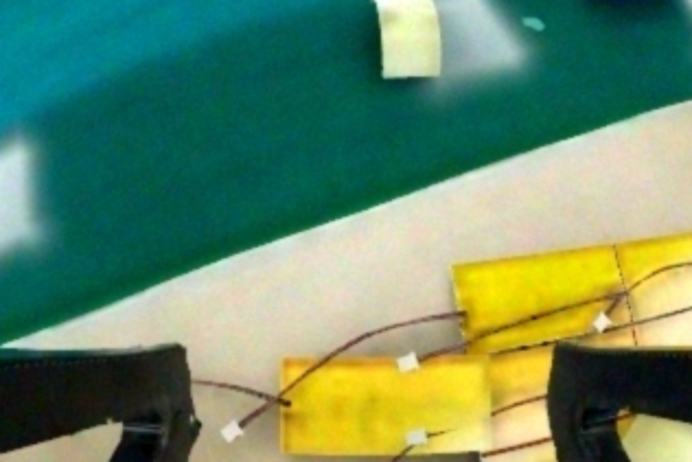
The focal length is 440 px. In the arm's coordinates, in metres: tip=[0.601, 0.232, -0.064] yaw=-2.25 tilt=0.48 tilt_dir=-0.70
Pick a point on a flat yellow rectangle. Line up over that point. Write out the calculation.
Flat yellow rectangle: pixel (344, 421)
Spot straight below the gripper: (365, 383)
Gap right in the picture ≈ -0.004 m
Gap up in the picture ≈ -0.009 m
Picture right, in the arm's axes = (cos(yaw), sin(yaw)) = (cos(-2.25), sin(-2.25)) = (-0.628, -0.778)
Picture up, in the arm's axes = (-sin(yaw), cos(yaw)) = (0.778, -0.628)
Move = gap right × picture right + gap up × picture up = -0.004 × (-0.628, -0.778) + (-0.009) × (0.778, -0.628) = (-0.004, 0.009) m
Target = tip + move = (0.601, 0.232) + (-0.004, 0.009) = (0.597, 0.241) m
Length of the move = √((-0.004)² + 0.009²) = 0.010 m
Already lined up (within 0.02 m)? 0.010 < 0.02, so yes
